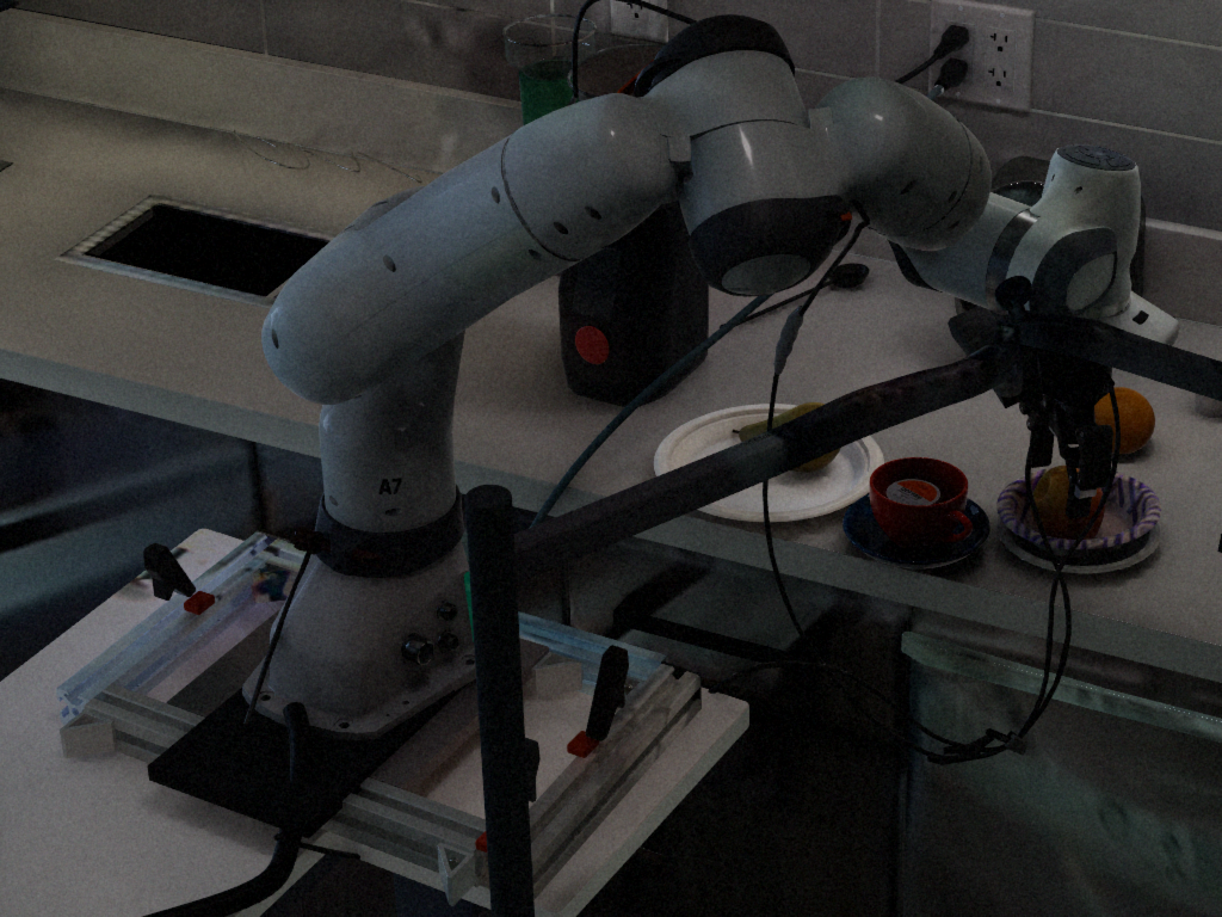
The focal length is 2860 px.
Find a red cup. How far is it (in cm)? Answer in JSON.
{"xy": [917, 528], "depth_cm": 261.9}
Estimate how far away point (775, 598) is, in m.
2.742
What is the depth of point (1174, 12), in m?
2.913
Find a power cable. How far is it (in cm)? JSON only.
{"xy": [551, 503], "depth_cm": 278.0}
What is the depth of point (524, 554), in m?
1.958
